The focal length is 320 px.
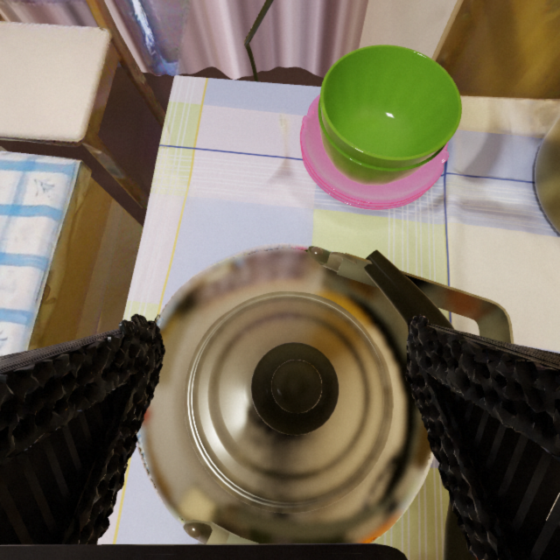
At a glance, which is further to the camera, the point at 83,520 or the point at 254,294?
the point at 254,294

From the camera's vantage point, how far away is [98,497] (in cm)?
6.9

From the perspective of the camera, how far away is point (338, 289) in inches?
8.03

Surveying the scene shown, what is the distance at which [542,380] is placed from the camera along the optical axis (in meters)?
0.051

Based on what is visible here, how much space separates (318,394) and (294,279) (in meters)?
0.085

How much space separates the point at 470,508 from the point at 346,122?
16.81 inches

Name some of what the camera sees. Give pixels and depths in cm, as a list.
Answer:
- green bowl (404, 115): 40.6 cm
- white chair (40, 73): 90.9 cm

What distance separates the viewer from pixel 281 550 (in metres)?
0.020

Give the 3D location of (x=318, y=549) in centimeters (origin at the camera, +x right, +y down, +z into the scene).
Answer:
(0.2, 1.7, 2.0)

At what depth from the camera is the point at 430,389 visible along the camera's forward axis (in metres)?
0.085

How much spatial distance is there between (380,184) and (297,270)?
0.231m

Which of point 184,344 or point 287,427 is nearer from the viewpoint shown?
point 287,427

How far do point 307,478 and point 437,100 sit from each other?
1.328 feet

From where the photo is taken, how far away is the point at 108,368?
0.075 metres

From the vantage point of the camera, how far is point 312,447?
0.165 metres

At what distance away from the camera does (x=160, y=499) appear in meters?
0.193

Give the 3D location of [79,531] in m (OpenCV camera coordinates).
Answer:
(-0.040, 0.050, 0.064)

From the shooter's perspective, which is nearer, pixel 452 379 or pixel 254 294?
pixel 452 379
